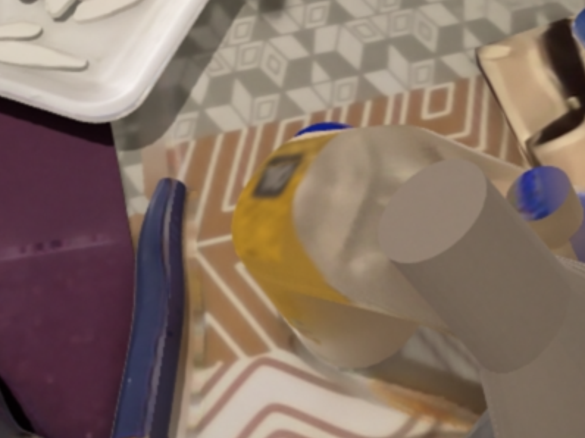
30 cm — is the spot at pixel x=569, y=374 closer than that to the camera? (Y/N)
Y.
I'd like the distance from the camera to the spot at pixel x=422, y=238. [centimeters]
14.7 cm from the camera.
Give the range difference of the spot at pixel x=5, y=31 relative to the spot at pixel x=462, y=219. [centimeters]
The gap is 33.9 cm.
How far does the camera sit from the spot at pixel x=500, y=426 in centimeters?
Somewhere near 16.8 cm.
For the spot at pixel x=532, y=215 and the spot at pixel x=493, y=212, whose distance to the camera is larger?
The spot at pixel x=532, y=215 sits farther back.
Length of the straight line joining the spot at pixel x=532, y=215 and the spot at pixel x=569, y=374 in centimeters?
That's roughly 11.3 cm.
